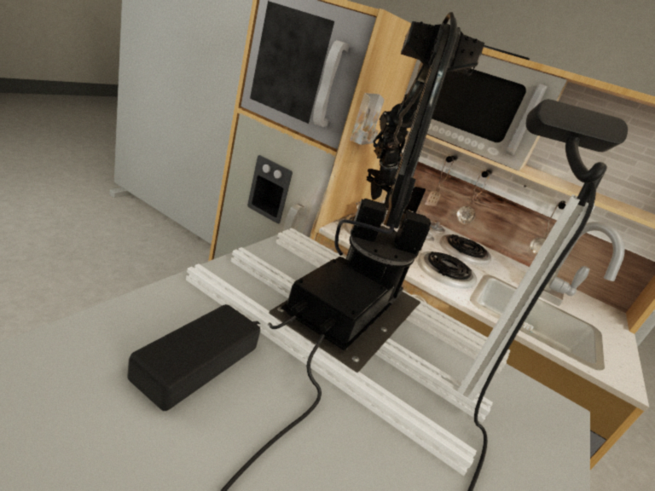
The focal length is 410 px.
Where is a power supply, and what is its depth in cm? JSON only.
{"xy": [186, 360], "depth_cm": 39.4}
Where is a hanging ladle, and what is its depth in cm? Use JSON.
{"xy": [459, 216], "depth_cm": 109.6}
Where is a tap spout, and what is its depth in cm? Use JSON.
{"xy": [615, 237], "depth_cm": 81.5}
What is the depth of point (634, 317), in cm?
93.6
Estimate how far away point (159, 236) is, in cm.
185.5
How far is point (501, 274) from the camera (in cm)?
99.8
